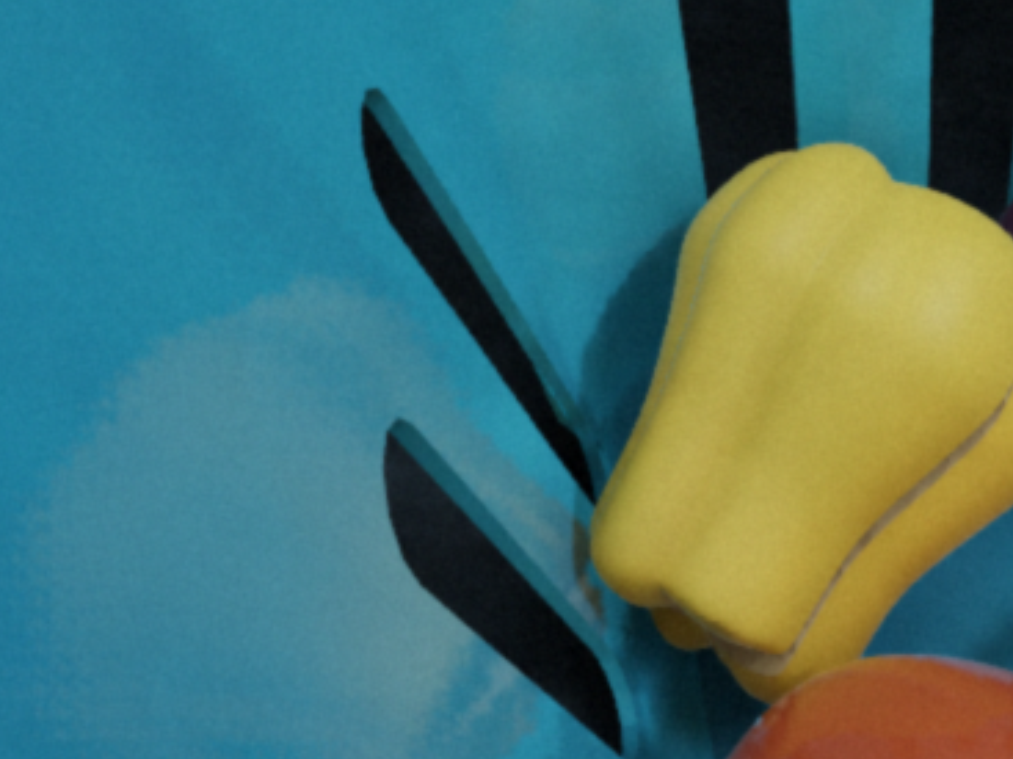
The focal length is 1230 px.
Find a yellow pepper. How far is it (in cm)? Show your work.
Pixel: (868, 274)
Endpoints: (722, 637), (899, 182)
Size in the image = sqrt((899 - 722)^2 + (637 - 182)^2) = 488 px
Actual size ≈ 5.2 cm
Depth = focal length * actual size / size in the image = 1230 * 5.2 / 488 = 13.1 cm
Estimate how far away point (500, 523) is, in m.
0.116
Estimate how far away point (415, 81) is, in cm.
12.3
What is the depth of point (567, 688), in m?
0.159
